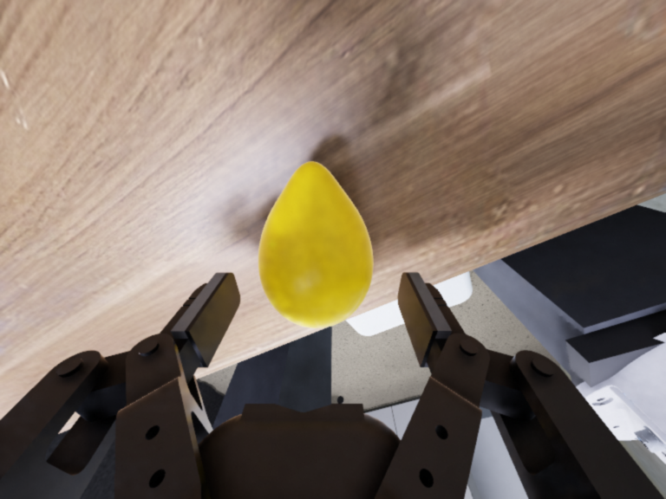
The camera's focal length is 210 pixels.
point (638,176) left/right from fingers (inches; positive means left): -7
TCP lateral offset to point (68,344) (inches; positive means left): +9
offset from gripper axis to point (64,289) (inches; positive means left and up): +8, -1
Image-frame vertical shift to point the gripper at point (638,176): up
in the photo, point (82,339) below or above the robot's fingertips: below
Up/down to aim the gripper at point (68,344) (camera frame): down
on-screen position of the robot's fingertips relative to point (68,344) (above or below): above
